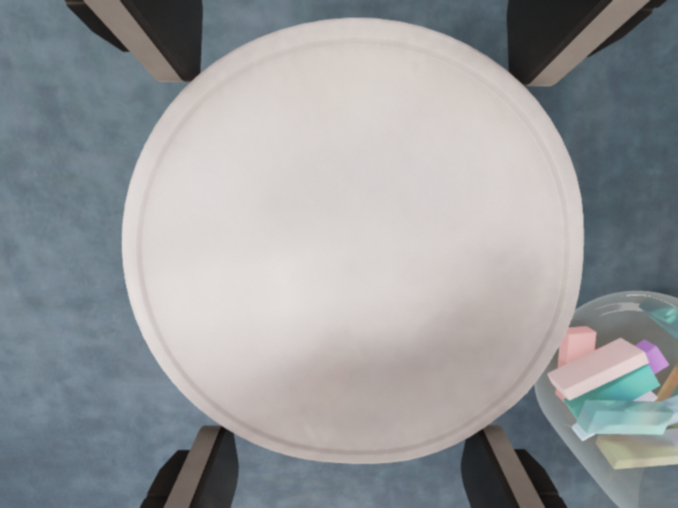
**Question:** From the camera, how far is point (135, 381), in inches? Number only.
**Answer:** 7.6

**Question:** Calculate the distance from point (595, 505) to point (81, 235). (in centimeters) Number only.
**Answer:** 35.0

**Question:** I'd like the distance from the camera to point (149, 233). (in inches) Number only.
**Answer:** 2.8

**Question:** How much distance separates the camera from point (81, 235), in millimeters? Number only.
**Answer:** 172

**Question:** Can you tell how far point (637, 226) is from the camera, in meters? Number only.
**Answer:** 0.172

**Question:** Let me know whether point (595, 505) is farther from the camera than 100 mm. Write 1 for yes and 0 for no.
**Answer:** 1

